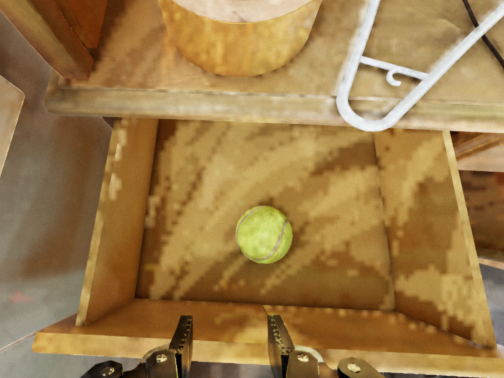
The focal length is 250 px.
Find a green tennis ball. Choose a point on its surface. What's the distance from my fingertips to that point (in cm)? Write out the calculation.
Where the fingertips would meet: pixel (231, 329), depth ≈ 14.9 cm
Green tennis ball: pixel (259, 238), depth ≈ 25.5 cm
Forward = object depth - fingertip depth = 25.5 - 14.9 = 10.6 cm
Right of the fingertips ≈ 2.9 cm
Down from the fingertips ≈ -2.6 cm
Total distance = sqrt(forward^2 + right^2 + down^2) = sqrt(10.6^2 + 2.9^2 + (-2.6)^2) = 11.3 cm
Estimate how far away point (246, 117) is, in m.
0.193
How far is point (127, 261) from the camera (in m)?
0.269
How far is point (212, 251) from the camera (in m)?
0.309
